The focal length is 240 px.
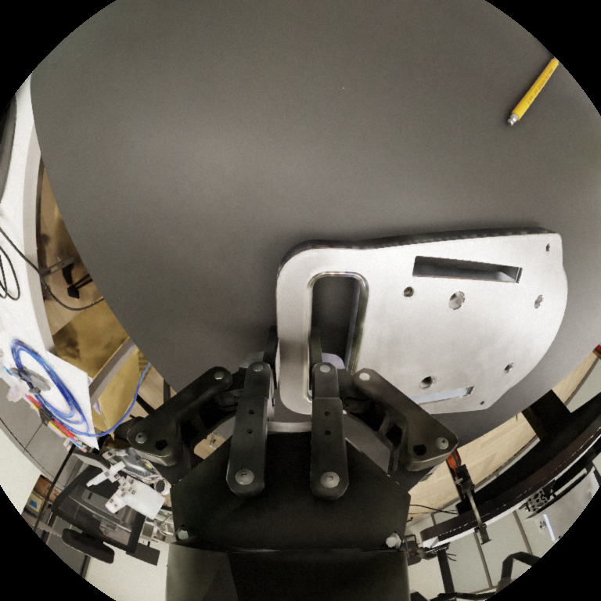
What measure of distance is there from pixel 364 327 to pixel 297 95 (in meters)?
0.139

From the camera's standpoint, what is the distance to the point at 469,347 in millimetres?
149

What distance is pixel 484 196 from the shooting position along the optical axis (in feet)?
0.400

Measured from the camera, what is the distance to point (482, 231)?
0.124m

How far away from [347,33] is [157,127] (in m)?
0.128

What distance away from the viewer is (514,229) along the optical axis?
12.2 cm

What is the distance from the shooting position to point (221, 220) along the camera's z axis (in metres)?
0.132

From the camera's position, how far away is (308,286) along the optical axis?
0.415 ft

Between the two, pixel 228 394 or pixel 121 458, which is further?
pixel 121 458

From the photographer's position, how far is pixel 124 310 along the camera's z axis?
0.517 ft

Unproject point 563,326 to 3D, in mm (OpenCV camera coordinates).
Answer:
(330, 33, 175)

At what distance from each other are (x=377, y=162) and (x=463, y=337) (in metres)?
0.130

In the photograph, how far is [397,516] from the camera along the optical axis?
0.165ft

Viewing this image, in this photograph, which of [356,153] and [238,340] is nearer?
[356,153]

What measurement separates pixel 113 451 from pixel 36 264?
3.152 ft

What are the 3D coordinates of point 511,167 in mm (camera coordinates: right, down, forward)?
(153, -97, 110)

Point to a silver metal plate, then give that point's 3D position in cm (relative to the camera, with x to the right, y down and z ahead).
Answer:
[395, 333], at (5.8, 2.0, 14.1)
